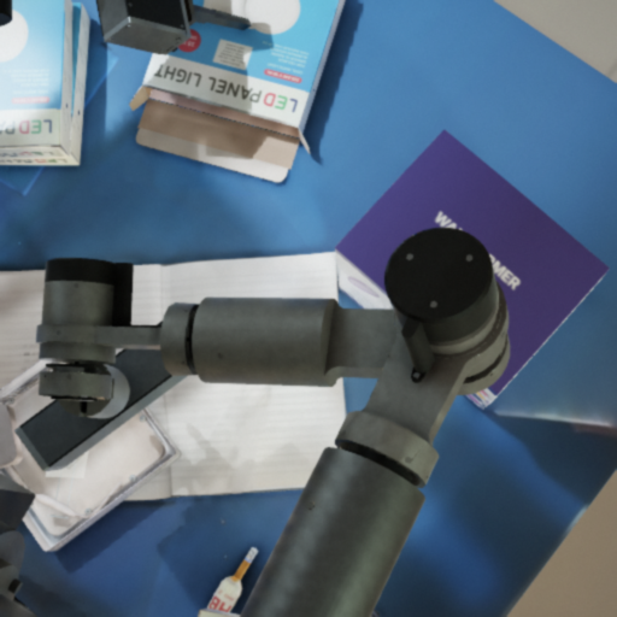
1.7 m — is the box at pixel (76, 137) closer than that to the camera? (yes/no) yes
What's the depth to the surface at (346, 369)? 0.75 m from the camera.
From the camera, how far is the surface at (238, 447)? 1.18 m.
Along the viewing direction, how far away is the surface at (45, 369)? That's 1.20 m.
